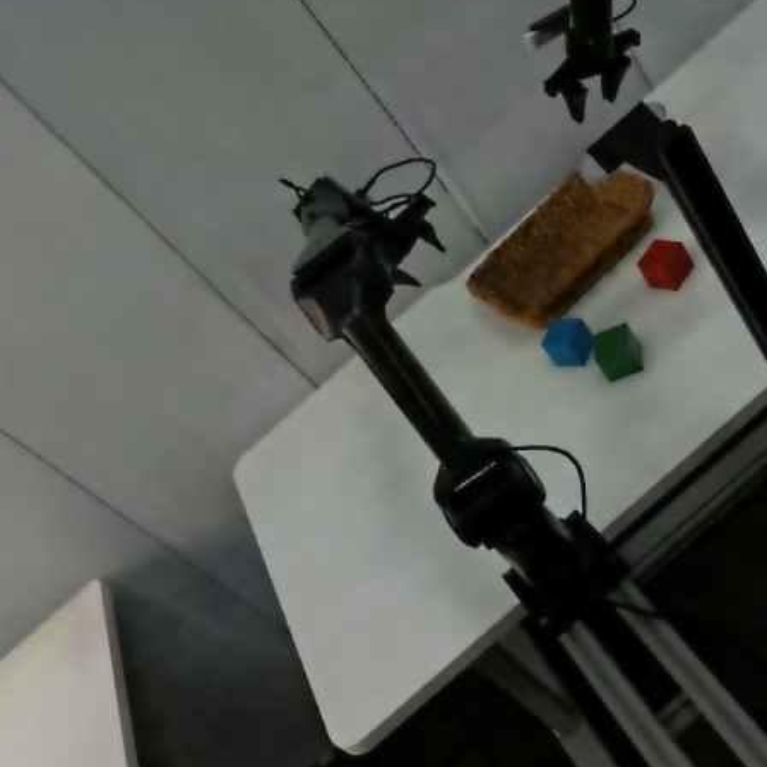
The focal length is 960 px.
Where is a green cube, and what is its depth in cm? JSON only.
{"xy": [617, 353], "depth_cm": 126.1}
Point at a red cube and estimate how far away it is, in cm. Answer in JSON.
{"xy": [670, 262], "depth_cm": 131.7}
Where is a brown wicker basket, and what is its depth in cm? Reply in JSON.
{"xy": [547, 286], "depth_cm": 150.0}
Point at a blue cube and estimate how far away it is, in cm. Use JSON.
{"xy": [567, 351], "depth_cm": 134.1}
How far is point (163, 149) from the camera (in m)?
1.449
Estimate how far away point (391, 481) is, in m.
1.443
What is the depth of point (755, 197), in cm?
136.8
